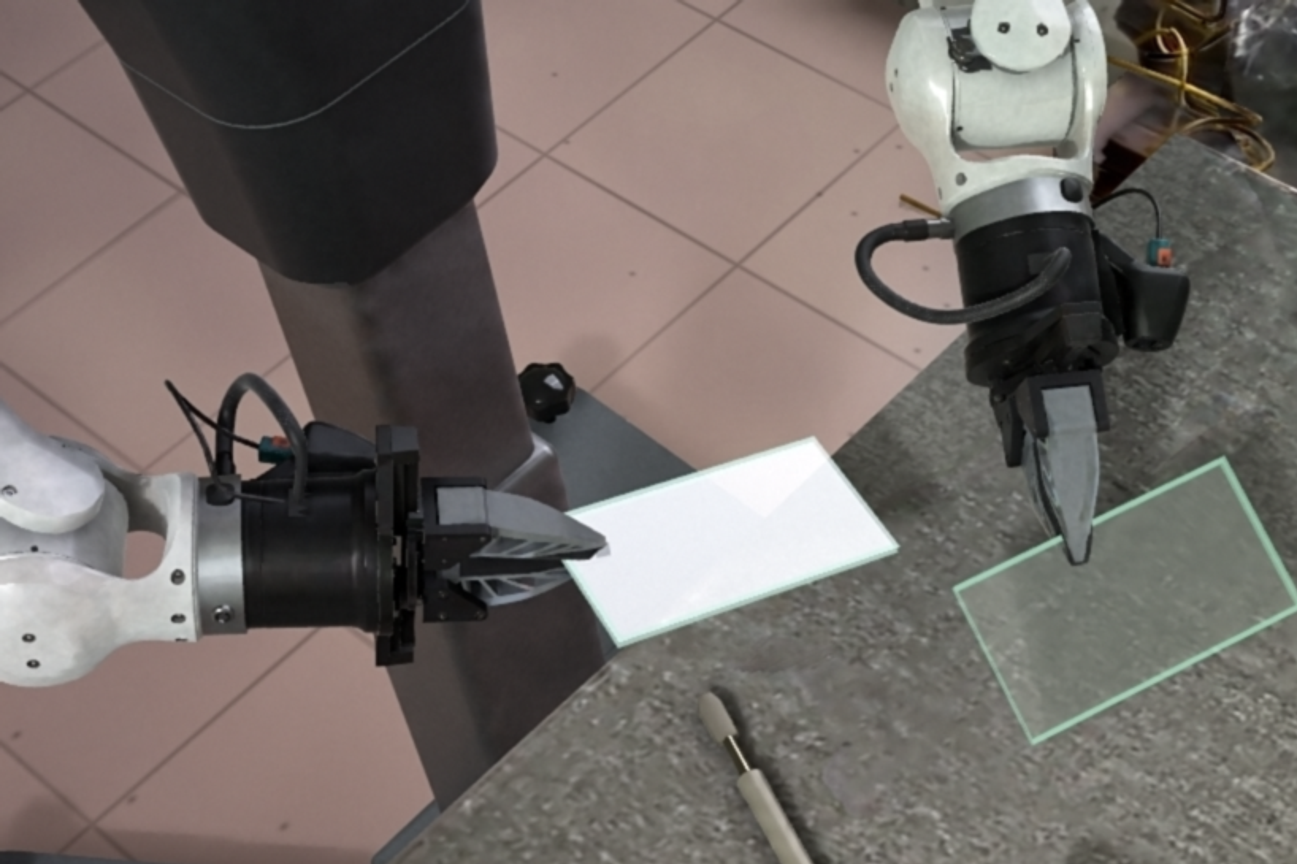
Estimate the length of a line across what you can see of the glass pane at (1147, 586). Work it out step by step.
Real size ≈ 16.0 cm
Edge pixels: (991, 667), (1263, 528)
Apparent size = √((1263 − 991)² + (667 − 528)²) = 305 px
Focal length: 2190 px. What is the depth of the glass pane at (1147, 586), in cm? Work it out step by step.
Depth = focal length × real size / apparent size = 2190 × 16.0 / 305 = 114.9 cm
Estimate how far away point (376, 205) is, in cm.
114.6
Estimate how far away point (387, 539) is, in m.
1.011
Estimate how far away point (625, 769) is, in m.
1.092
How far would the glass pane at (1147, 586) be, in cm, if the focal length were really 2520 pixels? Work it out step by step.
Depth = focal length × real size / apparent size = 2520 × 16.0 / 305 = 132.2 cm
